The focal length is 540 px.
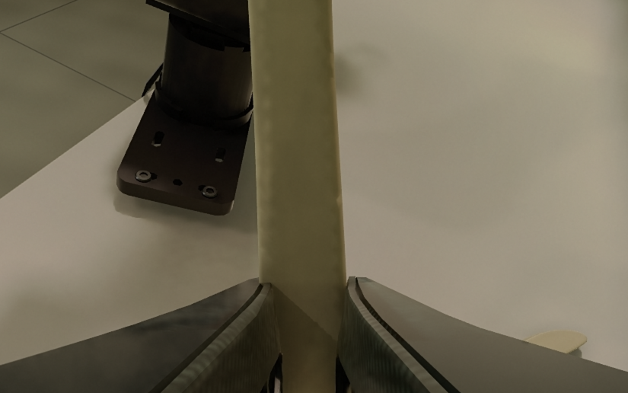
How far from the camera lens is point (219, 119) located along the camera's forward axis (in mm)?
360

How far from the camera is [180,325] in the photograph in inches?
1.72

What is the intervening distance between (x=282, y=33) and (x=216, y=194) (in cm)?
26.5

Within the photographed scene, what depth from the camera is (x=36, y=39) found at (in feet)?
5.781

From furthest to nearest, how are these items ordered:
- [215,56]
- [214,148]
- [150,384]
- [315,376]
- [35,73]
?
[35,73] > [214,148] > [215,56] > [315,376] > [150,384]

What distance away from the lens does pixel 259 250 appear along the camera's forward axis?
0.071 metres

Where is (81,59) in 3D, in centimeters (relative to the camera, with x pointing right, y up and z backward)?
(-75.3, 44.3, -175.4)

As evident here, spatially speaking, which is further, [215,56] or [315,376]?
[215,56]

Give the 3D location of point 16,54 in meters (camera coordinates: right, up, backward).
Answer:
(-0.924, 0.440, -1.675)

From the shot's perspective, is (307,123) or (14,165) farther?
(14,165)

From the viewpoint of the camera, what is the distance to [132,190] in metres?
0.311

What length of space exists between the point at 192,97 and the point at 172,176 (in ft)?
0.193

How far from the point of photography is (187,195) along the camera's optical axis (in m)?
0.314

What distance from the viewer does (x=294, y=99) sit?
0.064m

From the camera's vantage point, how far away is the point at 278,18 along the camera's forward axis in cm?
6.1

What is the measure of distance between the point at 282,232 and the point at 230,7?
243 millimetres

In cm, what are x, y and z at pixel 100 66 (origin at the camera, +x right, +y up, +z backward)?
(-69.5, 42.1, -175.6)

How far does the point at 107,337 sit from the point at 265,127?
0.033 meters

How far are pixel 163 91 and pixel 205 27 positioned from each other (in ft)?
0.194

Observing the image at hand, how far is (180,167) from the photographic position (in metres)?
0.329

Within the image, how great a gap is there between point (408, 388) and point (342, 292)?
1.64 inches

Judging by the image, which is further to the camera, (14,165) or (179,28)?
(14,165)

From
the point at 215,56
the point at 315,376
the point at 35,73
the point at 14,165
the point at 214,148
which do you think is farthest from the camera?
the point at 35,73
